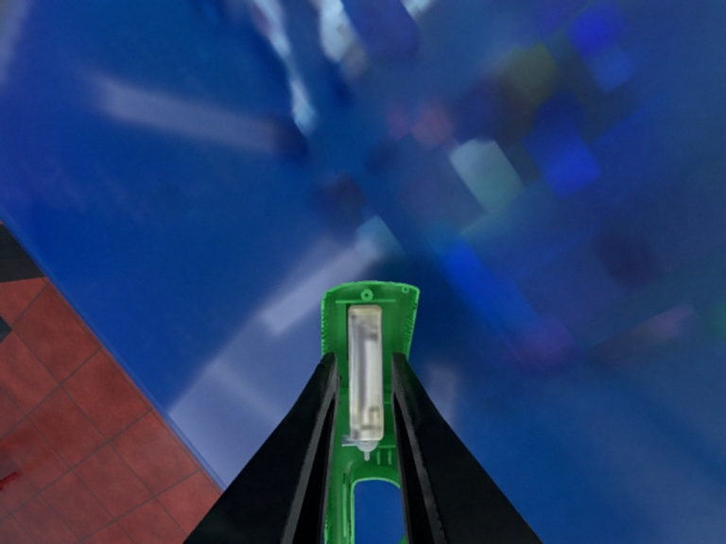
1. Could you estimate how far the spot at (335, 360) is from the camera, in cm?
Roughly 9cm.
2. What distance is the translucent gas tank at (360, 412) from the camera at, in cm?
It's 10cm away.
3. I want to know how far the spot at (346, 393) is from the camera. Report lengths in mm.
It's 102mm away.
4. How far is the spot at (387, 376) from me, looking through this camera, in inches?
About 4in from the camera.
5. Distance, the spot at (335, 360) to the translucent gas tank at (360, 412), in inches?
approx 1in
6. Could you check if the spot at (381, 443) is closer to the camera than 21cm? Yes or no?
yes
